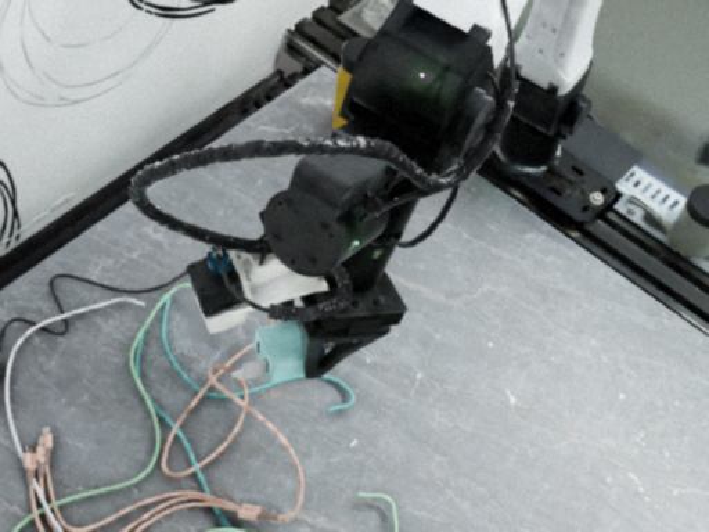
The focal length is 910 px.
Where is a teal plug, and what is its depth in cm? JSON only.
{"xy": [272, 353], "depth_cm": 69.6}
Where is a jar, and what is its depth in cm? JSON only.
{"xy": [686, 233], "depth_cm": 90.0}
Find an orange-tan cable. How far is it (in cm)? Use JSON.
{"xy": [247, 513], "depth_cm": 72.1}
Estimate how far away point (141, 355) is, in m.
0.82
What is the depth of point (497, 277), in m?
0.90
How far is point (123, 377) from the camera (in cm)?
80.2
